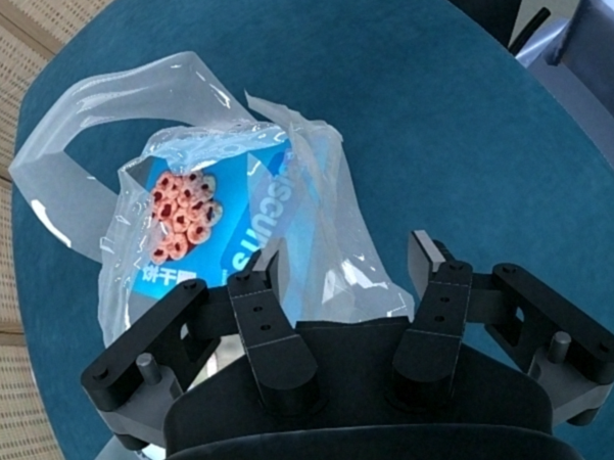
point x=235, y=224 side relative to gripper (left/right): left
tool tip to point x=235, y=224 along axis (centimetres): 6.5
